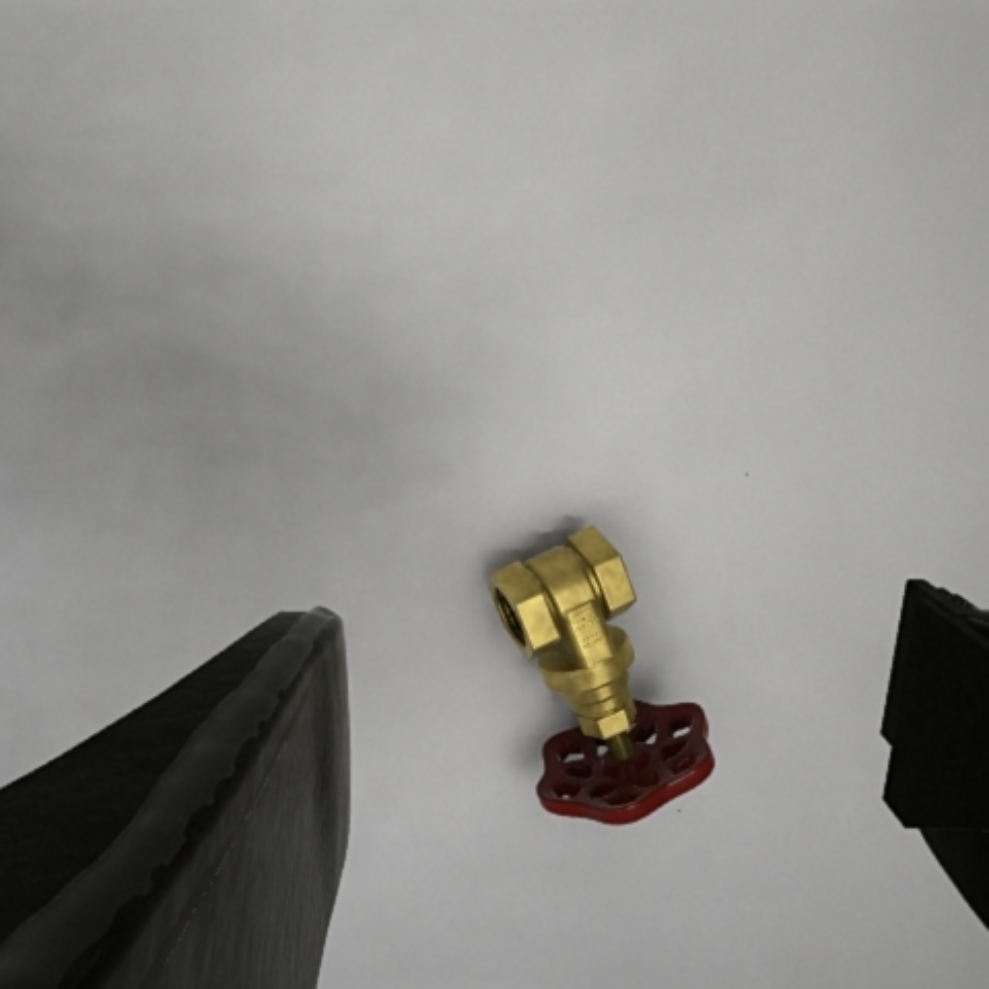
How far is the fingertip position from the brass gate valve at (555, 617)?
13.2 cm

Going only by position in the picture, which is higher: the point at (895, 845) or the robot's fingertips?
the robot's fingertips

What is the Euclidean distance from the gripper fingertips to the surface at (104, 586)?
15.0 cm

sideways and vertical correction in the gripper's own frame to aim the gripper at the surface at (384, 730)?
3.6 cm left, 8.8 cm down

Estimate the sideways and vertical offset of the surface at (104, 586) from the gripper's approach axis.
9.9 cm left, 3.4 cm down

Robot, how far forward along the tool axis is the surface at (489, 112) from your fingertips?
13.6 cm

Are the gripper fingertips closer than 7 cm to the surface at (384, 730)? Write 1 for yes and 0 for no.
0

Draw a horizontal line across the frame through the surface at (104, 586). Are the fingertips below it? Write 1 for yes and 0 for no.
1

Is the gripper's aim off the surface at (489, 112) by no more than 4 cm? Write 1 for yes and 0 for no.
0

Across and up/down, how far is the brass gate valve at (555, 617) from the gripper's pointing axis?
0.9 cm right, 4.9 cm down

